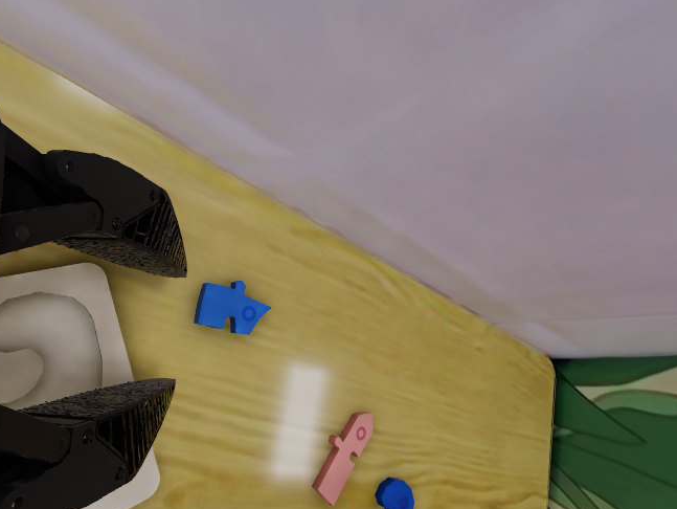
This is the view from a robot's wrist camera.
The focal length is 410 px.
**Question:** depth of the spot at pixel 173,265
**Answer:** 166 millimeters

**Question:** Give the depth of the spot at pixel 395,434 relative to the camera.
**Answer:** 337 millimeters

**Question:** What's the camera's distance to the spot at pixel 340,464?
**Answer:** 287 millimeters

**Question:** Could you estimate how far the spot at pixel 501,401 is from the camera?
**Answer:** 450 millimeters

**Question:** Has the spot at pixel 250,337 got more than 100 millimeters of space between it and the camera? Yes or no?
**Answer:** yes

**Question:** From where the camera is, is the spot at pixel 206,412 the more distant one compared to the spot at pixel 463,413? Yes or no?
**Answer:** no

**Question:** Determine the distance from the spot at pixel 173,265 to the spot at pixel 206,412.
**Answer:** 114 millimeters

